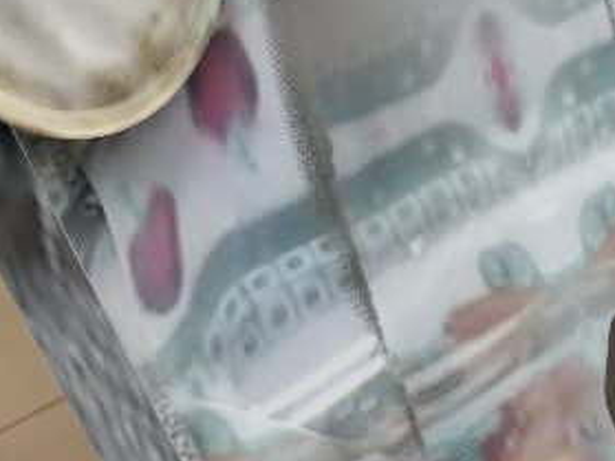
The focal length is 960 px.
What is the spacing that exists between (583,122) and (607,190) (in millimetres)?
27

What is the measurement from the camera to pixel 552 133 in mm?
320

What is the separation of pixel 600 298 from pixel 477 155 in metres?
0.071

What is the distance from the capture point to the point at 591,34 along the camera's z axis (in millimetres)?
317

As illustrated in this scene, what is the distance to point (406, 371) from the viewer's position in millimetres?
319

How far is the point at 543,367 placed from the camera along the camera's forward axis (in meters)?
0.335

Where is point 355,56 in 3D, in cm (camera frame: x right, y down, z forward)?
(1.4, -5.2, 28.6)

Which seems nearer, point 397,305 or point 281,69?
point 281,69

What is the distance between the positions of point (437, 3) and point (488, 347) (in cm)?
11.6

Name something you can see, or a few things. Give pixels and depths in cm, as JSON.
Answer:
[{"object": "round cream-white disc", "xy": [100, 16], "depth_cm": 24.5}]

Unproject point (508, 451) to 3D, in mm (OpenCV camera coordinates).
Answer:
(70, 76, 336)

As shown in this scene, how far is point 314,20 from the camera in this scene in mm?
275

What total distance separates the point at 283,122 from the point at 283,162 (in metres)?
0.012

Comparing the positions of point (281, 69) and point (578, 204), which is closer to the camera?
point (281, 69)

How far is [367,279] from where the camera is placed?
0.309 m

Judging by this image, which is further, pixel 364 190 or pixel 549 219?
pixel 549 219

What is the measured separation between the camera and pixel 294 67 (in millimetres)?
278

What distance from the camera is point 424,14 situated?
0.289m
